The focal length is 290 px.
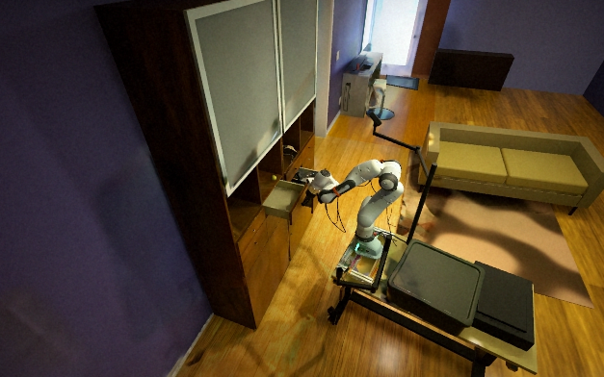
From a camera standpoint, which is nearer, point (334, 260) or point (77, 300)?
point (77, 300)

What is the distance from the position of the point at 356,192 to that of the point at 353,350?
6.323 ft

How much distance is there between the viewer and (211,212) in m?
1.596

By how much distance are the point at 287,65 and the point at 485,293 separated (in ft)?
6.024

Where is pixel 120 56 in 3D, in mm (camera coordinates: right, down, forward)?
(-729, -533, 1164)

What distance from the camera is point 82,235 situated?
123.9 centimetres

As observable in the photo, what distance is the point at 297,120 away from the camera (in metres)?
2.322

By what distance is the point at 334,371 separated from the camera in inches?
84.92

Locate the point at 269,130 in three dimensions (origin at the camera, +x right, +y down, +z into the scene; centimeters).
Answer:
(-20.3, -36.0, 179.7)

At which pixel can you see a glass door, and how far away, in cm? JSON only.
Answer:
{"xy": [234, 83], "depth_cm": 133.4}

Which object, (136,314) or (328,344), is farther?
(328,344)

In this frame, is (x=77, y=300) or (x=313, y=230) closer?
(x=77, y=300)

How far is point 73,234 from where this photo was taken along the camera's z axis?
3.946ft

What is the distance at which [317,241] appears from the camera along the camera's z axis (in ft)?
10.224

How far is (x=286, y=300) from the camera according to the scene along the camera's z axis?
2.596 metres

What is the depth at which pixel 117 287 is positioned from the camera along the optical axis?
1.475 meters

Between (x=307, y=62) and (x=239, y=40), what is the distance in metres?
0.976

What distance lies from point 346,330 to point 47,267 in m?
2.035

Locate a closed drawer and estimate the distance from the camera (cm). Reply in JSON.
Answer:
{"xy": [298, 159], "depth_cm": 244.2}
